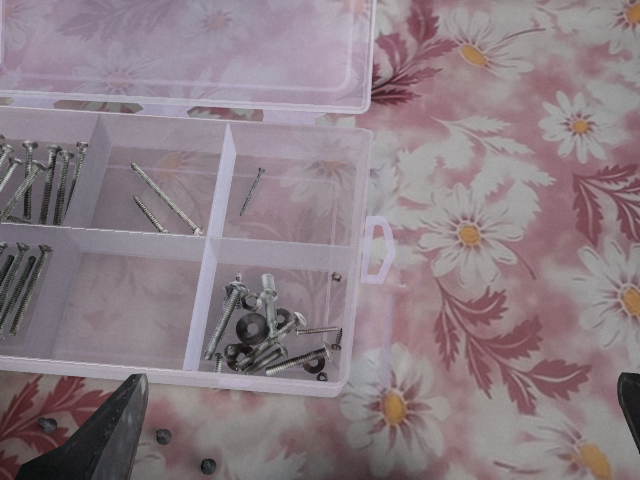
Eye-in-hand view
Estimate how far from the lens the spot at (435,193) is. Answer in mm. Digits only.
438
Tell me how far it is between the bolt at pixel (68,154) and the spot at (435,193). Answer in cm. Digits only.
22.7
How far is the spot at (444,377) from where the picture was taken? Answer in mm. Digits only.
384
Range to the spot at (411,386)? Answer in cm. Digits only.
38.2
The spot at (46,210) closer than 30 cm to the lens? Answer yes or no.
No.
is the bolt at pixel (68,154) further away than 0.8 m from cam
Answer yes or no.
No.
